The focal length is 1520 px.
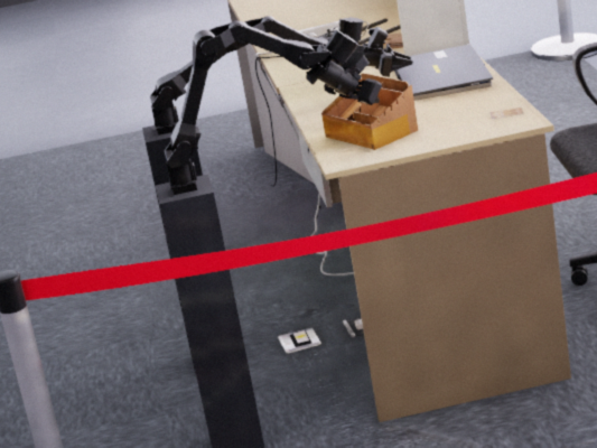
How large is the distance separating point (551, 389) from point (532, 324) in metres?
0.199

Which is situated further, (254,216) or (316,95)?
(254,216)

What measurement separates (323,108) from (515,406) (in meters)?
0.999

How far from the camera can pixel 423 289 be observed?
400.8 centimetres

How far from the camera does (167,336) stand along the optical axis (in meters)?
4.830

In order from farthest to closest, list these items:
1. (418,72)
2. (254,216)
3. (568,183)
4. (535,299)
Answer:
(254,216) → (418,72) → (535,299) → (568,183)

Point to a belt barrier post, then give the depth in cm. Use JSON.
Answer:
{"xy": [14, 300], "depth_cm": 320.7}

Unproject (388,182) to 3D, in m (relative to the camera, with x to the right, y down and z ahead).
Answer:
(0.229, -0.107, 3.881)

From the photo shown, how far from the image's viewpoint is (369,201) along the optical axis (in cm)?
389.1

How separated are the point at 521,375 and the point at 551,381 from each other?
9.1 centimetres

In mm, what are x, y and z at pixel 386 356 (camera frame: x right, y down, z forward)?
(237, 355, 4062)

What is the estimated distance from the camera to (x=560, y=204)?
17.354 ft

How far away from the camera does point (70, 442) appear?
4.304 metres

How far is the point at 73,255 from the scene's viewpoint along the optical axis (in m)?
5.567

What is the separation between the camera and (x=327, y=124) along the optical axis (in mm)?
4074

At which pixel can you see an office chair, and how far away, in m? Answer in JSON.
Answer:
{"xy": [595, 146], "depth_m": 4.489}

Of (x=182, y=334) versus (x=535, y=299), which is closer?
(x=535, y=299)

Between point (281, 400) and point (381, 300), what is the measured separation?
20.65 inches

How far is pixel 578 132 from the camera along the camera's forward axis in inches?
181.26
